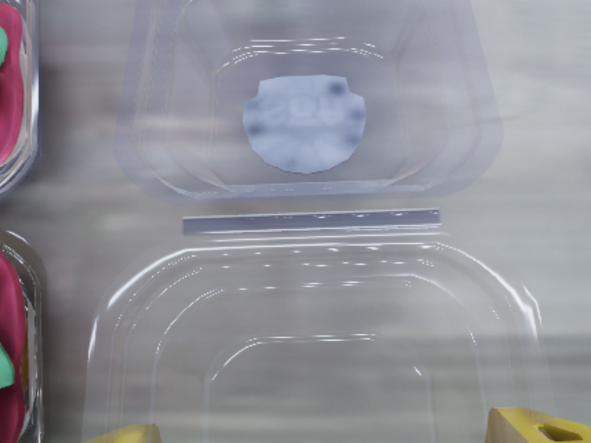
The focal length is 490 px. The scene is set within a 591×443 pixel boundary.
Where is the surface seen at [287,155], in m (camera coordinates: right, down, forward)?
(-0.002, -0.017, 0.127)

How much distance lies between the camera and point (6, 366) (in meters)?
0.136

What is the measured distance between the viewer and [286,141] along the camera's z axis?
5.08 inches

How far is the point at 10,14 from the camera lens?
0.494 feet

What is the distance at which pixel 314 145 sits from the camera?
128 mm

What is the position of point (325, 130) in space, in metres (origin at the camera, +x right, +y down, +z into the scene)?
(0.008, -0.024, 0.130)

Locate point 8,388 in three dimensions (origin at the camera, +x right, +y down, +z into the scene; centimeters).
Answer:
(-8.3, 4.8, 14.2)

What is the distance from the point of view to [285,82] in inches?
5.45

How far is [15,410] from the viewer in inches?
5.54

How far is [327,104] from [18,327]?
0.110 meters

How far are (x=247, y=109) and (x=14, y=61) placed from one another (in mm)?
76

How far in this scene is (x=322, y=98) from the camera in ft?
0.443

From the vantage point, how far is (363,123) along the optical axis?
13.1cm

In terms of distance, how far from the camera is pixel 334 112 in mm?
133
